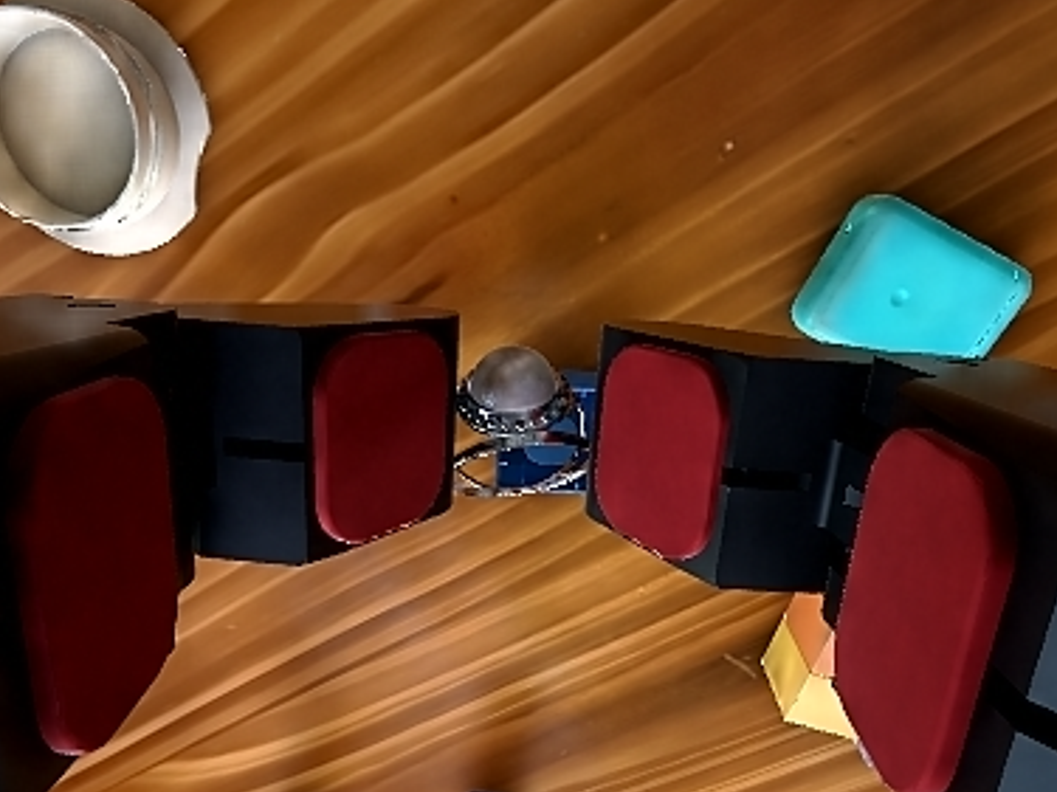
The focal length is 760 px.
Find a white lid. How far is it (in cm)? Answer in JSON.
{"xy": [54, 136], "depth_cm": 20.8}
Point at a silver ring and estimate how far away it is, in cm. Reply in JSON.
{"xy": [505, 412], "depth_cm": 14.6}
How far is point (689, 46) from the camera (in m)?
0.198
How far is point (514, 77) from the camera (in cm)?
20.2
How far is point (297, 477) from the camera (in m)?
0.117
